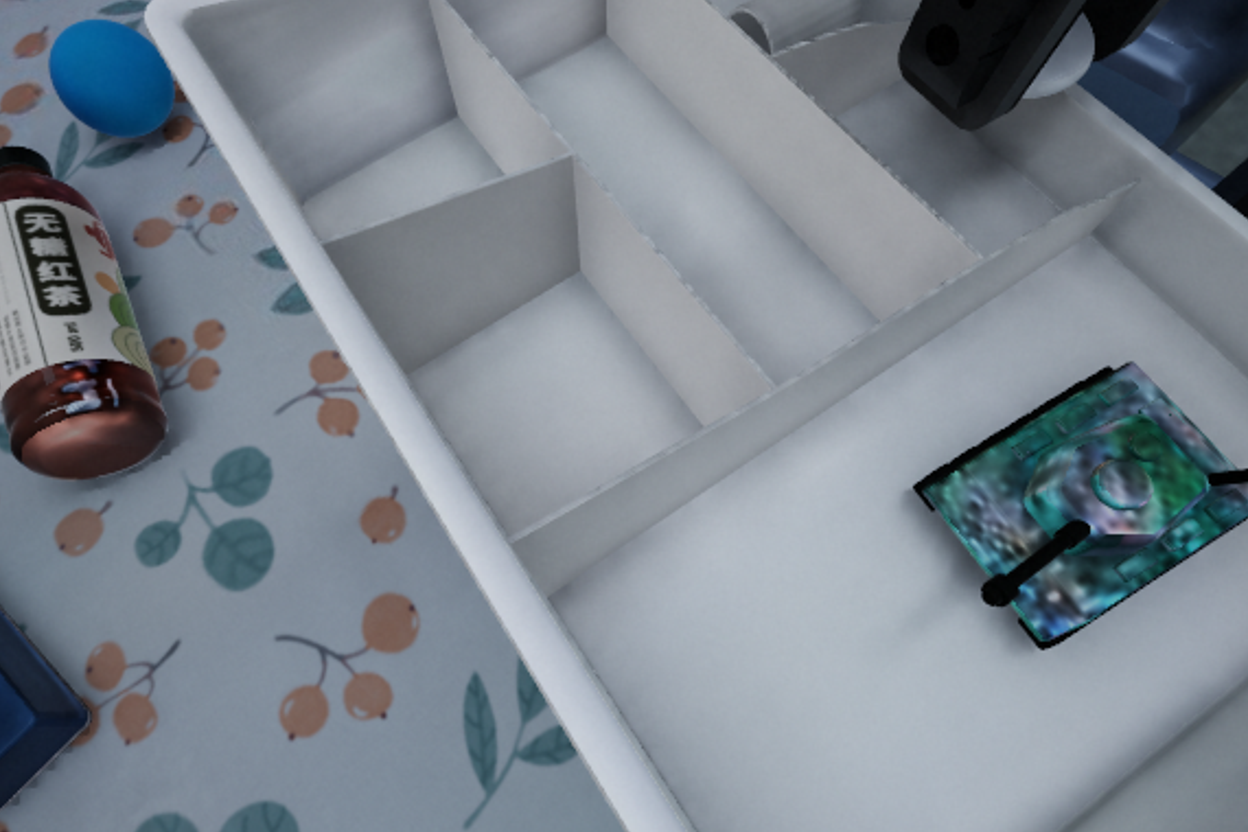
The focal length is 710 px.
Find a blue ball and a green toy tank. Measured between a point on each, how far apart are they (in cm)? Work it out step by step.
Blue ball: at (112, 58), depth: about 40.1 cm
Green toy tank: at (1038, 522), depth: about 12.3 cm
Offset across the image: about 40.5 cm
Depth offset = 40.1 - 12.3 = 27.8 cm
Straight-line distance = sqrt(offset across the image^2 + depth offset^2) = sqrt(40.5^2 + 27.8^2) = 49.1 cm
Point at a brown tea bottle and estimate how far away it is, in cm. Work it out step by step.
Location: (9, 228)
Edge pixels: (5, 166), (102, 476)
Span in the image = sqrt((102 - 5)^2 + (476 - 166)^2) = 325 px
Actual span: about 17.1 cm
Depth = focal length * actual span / span in the image = 710 * 17.1 / 325 = 37.4 cm
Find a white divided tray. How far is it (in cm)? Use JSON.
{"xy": [692, 53], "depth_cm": 16.3}
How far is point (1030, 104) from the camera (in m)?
0.157
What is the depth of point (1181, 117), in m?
0.480
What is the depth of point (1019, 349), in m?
0.153
